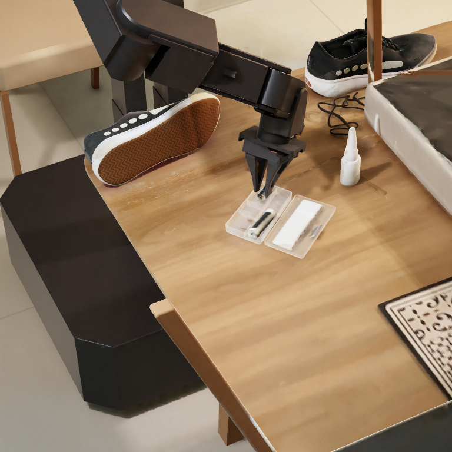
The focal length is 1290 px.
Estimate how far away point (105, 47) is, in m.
1.94
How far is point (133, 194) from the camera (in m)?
2.24
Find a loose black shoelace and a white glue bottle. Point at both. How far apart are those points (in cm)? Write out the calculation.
Loose black shoelace: at (350, 107), depth: about 239.0 cm
White glue bottle: at (351, 169), depth: about 221.5 cm
Offset in the image plane: about 12.3 cm
Depth offset = 239.0 - 221.5 = 17.5 cm
Total distance = sqrt(offset in the image plane^2 + depth offset^2) = sqrt(12.3^2 + 17.5^2) = 21.4 cm
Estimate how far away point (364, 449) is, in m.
1.73
